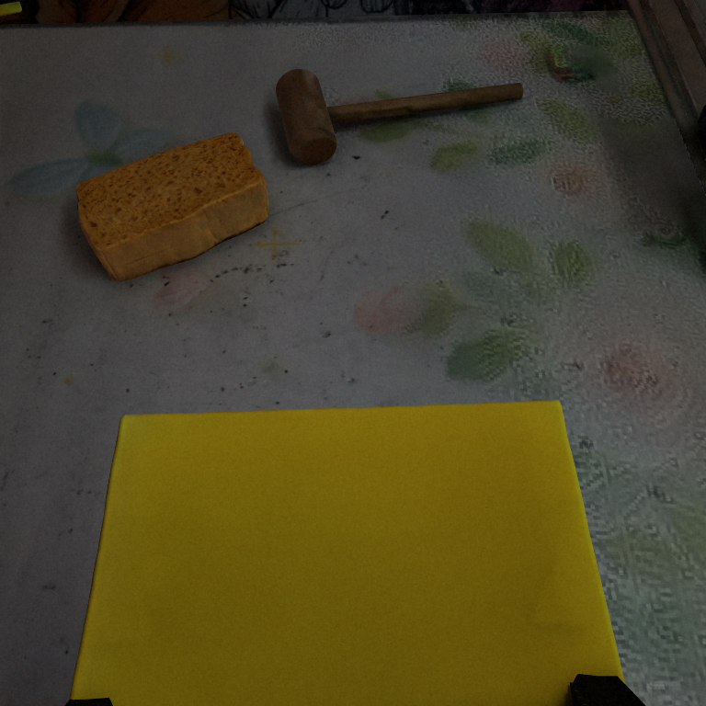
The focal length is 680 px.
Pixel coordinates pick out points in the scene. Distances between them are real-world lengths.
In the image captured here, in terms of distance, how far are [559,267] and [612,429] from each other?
112mm

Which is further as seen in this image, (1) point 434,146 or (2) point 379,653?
(1) point 434,146

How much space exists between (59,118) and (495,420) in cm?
51.0

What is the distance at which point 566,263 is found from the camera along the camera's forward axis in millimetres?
422

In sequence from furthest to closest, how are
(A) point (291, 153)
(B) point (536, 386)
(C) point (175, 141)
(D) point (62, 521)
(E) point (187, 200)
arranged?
(C) point (175, 141) > (A) point (291, 153) > (E) point (187, 200) > (B) point (536, 386) > (D) point (62, 521)

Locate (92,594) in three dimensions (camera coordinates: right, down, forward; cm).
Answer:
(-3.5, 3.2, 9.1)

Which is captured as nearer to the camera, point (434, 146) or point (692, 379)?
point (692, 379)

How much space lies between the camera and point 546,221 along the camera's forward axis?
44.2 centimetres

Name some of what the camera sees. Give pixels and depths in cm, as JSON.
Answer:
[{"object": "wooden mallet", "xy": [310, 118], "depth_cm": 45.2}, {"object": "orange cleaning sponge", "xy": [187, 219], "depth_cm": 40.4}]

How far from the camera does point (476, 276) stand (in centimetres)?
41.7

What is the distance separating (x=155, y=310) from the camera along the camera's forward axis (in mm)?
408

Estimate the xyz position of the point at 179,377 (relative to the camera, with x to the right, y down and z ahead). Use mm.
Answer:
(-97, 14, 381)

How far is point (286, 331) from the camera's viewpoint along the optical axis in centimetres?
39.7

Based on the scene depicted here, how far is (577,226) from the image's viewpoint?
439 millimetres

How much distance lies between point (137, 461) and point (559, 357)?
1.048 ft

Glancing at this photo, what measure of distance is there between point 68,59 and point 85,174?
0.472 ft

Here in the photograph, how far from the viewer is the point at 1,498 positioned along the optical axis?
343 mm

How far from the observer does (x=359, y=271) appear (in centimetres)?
42.1
